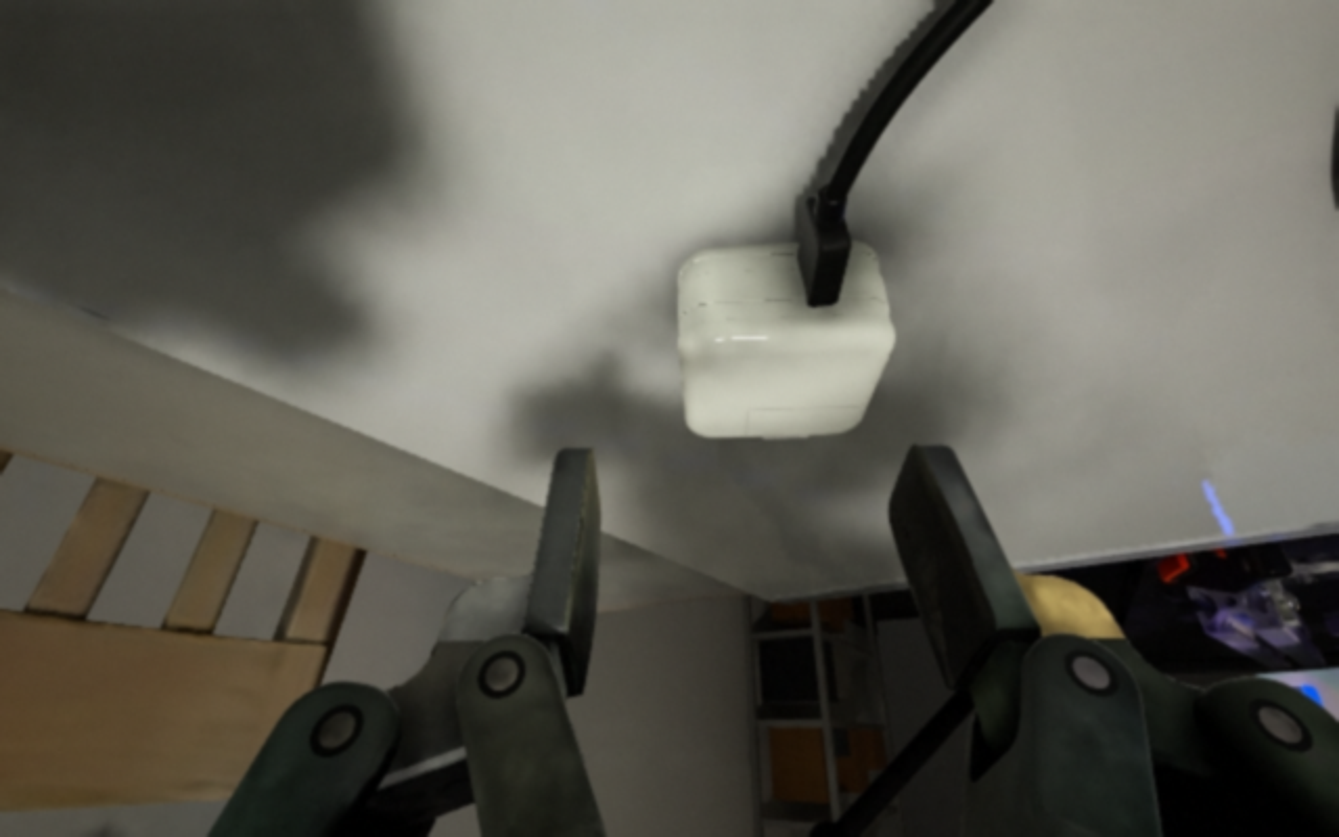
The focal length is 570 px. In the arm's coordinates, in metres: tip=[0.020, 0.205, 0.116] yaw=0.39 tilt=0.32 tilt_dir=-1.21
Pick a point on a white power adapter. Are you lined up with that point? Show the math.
White power adapter: at (773, 363)
Where the gripper would land: (742, 384)
Gap right in the image ≈ 0.006 m
Gap up in the image ≈ 0.008 m
Image right, in the arm's axes = (cos(yaw), sin(yaw)) = (cos(0.39), sin(0.39)) = (0.925, 0.380)
Image up, in the arm's axes = (-sin(yaw), cos(yaw)) = (-0.380, 0.925)
Move = gap right × image right + gap up × image up = 0.006 × (0.925, 0.380) + 0.008 × (-0.380, 0.925) = (0.003, 0.010) m
Target = tip + move = (0.020, 0.205) + (0.003, 0.010) = (0.023, 0.215) m
Length of the move = √(0.003² + 0.010²) = 0.010 m
Lined up (within 0.02 m)? 0.010 < 0.02, so yes
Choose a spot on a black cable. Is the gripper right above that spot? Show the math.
Black cable: at (886, 101)
Where the gripper would land: (742, 384)
Gap right in the image ≈ 0.017 m
Gap up in the image ≈ 0.056 m
Image right, in the arm's axes = (cos(yaw), sin(yaw)) = (cos(0.39), sin(0.39)) = (0.925, 0.380)
Image up, in the arm's axes = (-sin(yaw), cos(yaw)) = (-0.380, 0.925)
Move = gap right × image right + gap up × image up = 0.017 × (0.925, 0.380) + 0.056 × (-0.380, 0.925) = (-0.006, 0.058) m
Target = tip + move = (0.020, 0.205) + (-0.006, 0.058) = (0.014, 0.263) m
Length of the move = √((-0.006)² + 0.058²) = 0.058 m
Lined up (within 0.02 m)? 0.058 ≥ 0.02, so no
